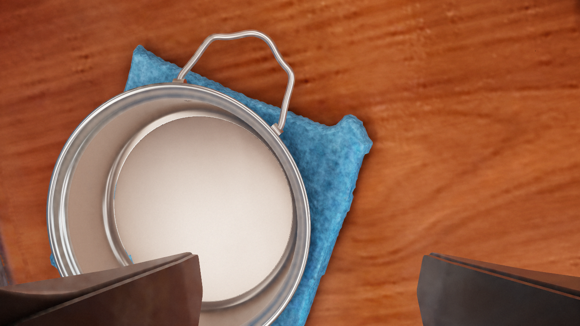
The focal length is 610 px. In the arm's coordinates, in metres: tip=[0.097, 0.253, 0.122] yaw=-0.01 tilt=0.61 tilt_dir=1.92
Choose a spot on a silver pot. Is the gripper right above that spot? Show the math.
Silver pot: pixel (202, 203)
Spot straight below the gripper: (374, 192)
Error right in the image ≈ -0.068 m
Error up in the image ≈ -0.006 m
Image right, in the arm's axes = (cos(yaw), sin(yaw)) = (cos(-0.01), sin(-0.01)) = (1.000, -0.010)
Image up, in the arm's axes = (-sin(yaw), cos(yaw)) = (0.010, 1.000)
Move = error right · image right + error up · image up = -0.068 · (1.000, -0.010) + (-0.006) · (0.010, 1.000) = (-0.068, -0.005) m
New position = tip + move = (0.097, 0.253) + (-0.068, -0.005) = (0.029, 0.248) m
Length of the move = √((-0.068)² + (-0.005)²) = 0.068 m
Lined up (within 0.02 m)? 0.068 ≥ 0.02, so no
